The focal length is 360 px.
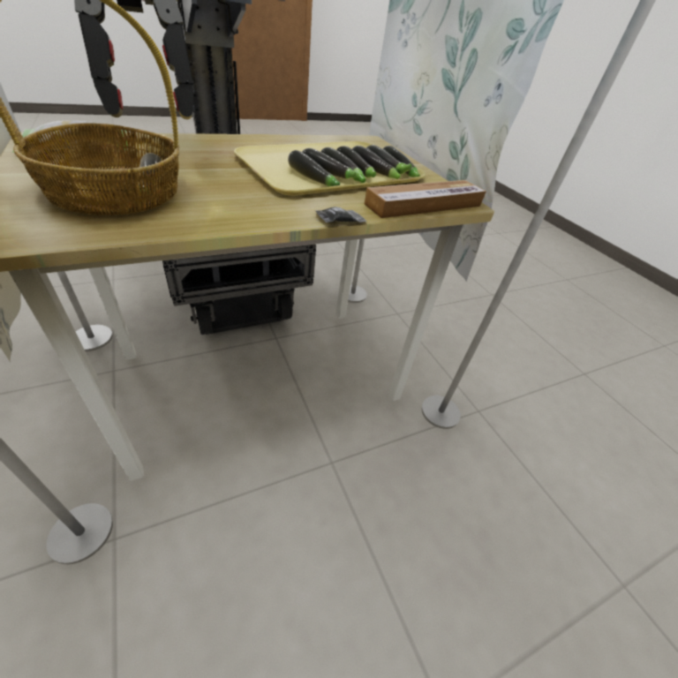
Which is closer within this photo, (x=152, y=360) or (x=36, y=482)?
(x=36, y=482)

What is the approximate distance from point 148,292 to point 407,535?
1.447m

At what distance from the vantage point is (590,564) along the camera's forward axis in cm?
100.5

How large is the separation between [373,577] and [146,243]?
0.922 meters

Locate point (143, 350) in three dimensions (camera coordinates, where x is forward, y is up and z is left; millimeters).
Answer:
(1395, -42, 750)

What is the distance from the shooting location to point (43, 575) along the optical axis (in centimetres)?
85.0

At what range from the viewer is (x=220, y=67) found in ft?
3.876

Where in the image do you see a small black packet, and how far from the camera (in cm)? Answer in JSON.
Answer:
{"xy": [331, 212], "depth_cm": 70.5}

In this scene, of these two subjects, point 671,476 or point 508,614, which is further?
point 671,476

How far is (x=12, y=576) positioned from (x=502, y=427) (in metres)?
1.448

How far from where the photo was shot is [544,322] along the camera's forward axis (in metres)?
1.832

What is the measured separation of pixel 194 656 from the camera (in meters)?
0.777

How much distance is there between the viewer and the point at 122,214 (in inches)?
25.01

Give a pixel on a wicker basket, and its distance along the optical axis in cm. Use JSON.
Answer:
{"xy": [114, 188], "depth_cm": 59.0}

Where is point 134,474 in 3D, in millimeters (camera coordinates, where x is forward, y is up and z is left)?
(1015, -378, 571)

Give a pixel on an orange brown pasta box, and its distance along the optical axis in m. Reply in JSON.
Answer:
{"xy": [473, 196], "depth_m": 0.835}

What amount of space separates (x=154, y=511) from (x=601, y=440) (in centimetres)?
149.8

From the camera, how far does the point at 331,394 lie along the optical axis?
1.341 meters

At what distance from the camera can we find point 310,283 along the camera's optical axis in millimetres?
1430

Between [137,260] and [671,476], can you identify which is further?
[671,476]
